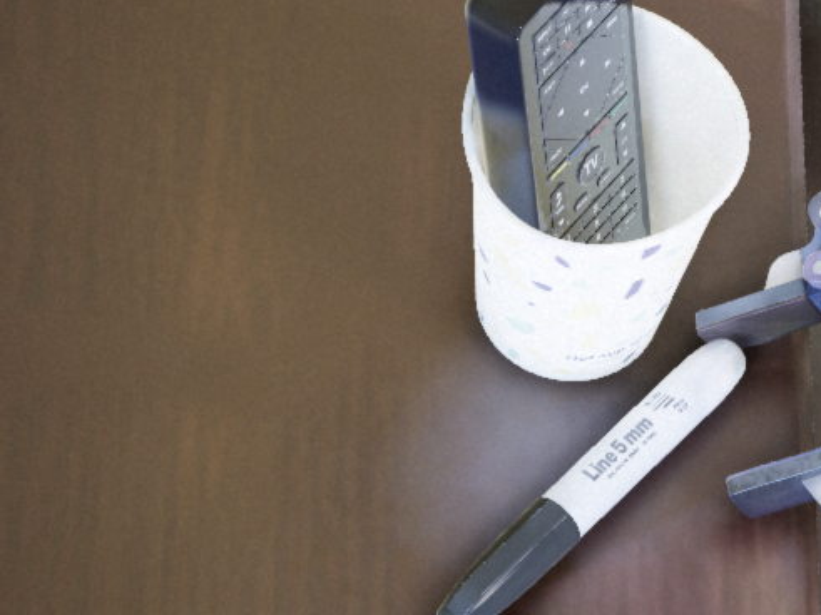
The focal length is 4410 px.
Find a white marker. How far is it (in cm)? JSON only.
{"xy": [664, 421], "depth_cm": 139.1}
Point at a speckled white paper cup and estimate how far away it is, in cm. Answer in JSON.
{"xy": [693, 112], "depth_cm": 137.0}
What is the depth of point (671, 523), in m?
1.393
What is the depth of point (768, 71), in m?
1.482
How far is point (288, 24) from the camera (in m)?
1.469
